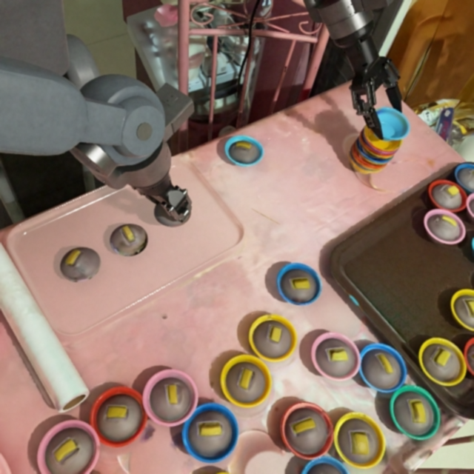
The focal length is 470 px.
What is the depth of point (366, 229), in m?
0.869
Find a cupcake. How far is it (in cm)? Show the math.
Location: (303, 283)
Opposite edges: (276, 284), (321, 284)
Apparent size = 321 - 276 = 45 px
True size ~ 7.6 cm
Depth = focal length * true size / apparent size = 470 * 7.6 / 45 = 79.4 cm
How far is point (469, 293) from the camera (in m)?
0.826
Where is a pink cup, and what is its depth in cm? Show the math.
Location: (175, 372)
Opposite edges: (169, 369), (169, 426)
Apparent size = 426 - 369 = 57 px
True size ~ 7.7 cm
Depth = focal length * true size / apparent size = 470 * 7.7 / 57 = 63.5 cm
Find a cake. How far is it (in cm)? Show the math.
Location: (79, 449)
Opposite edges: (45, 450), (94, 450)
Apparent size = 94 - 45 = 49 px
True size ~ 6.1 cm
Depth = focal length * true size / apparent size = 470 * 6.1 / 49 = 58.5 cm
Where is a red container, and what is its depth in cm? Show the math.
Location: (310, 438)
Opposite edges: (288, 448), (325, 411)
Apparent size = sqrt((325 - 288)**2 + (448 - 411)**2) = 52 px
True size ~ 7.6 cm
Depth = focal length * true size / apparent size = 470 * 7.6 / 52 = 68.7 cm
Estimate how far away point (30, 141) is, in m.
0.404
